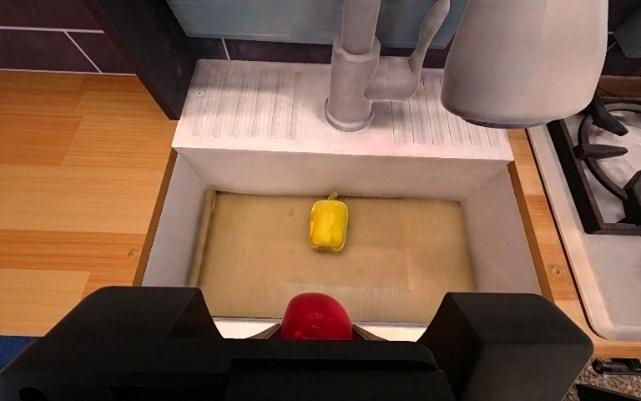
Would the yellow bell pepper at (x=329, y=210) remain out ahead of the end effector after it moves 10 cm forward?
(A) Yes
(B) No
(A) Yes
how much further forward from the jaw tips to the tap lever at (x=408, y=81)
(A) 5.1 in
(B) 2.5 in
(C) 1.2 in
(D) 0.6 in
(A) 5.1 in
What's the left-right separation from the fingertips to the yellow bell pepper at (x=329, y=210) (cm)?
right by 1.4 cm
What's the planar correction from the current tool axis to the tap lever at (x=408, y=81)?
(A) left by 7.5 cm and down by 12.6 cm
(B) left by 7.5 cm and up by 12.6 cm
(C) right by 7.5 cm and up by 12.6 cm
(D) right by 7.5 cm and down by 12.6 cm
(C) right by 7.5 cm and up by 12.6 cm
